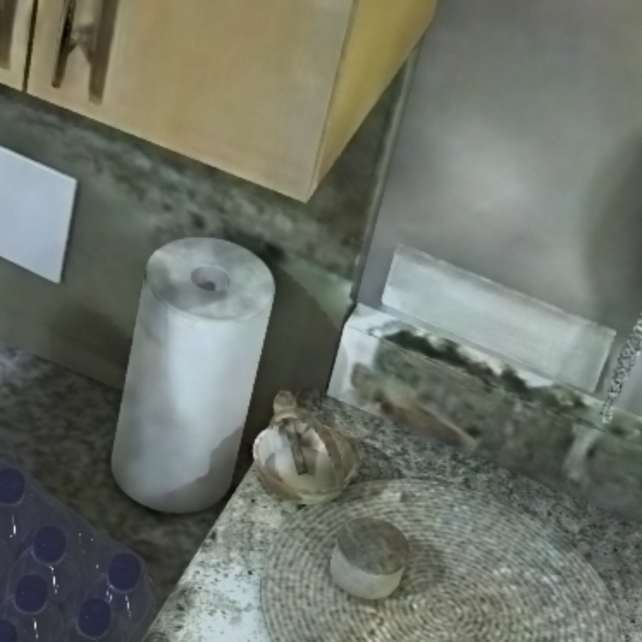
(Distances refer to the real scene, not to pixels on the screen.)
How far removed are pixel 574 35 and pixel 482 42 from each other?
0.094m

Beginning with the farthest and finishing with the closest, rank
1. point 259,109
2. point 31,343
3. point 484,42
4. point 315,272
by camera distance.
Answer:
point 31,343
point 315,272
point 484,42
point 259,109

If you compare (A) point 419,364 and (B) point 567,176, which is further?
(A) point 419,364

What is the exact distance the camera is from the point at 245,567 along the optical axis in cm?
225.4

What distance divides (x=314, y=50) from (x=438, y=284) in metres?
0.570

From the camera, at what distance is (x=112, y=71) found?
194.0 centimetres

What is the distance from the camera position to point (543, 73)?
2184 millimetres

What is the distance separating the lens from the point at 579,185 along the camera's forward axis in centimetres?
224.3

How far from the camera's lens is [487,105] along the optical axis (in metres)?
2.229

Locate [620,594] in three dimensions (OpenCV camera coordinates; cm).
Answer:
(30.9, 28.2, 232.3)

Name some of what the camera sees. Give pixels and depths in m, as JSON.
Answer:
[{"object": "paper towel roll", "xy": [172, 348], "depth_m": 2.300}]

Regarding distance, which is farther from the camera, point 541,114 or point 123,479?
point 123,479

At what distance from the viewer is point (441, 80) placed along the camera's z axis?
2232 millimetres

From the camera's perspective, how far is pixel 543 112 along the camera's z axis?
2210 millimetres

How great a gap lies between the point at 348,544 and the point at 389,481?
160 mm

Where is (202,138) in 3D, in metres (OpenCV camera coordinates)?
(-0.103, -0.159, 1.946)

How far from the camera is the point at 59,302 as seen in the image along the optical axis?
2538 millimetres

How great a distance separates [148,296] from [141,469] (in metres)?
0.222
